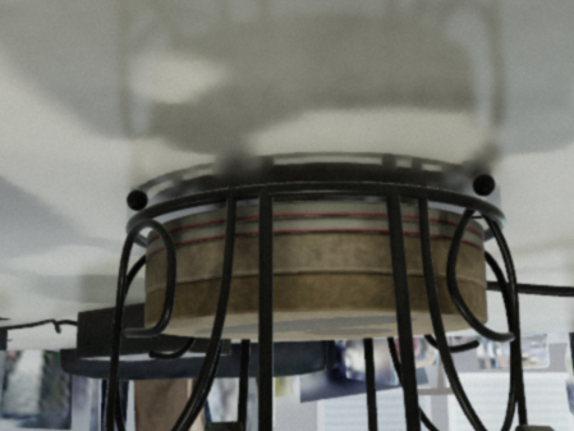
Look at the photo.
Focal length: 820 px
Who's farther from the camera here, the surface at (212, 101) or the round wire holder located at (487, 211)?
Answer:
the round wire holder located at (487, 211)
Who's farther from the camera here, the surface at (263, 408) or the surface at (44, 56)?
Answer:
the surface at (263, 408)
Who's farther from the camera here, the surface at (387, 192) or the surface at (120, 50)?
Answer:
the surface at (387, 192)
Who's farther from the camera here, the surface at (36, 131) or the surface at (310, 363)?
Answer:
the surface at (310, 363)
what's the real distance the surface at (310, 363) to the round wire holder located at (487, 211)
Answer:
~84.4cm
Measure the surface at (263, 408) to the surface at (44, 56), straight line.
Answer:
~9.2cm
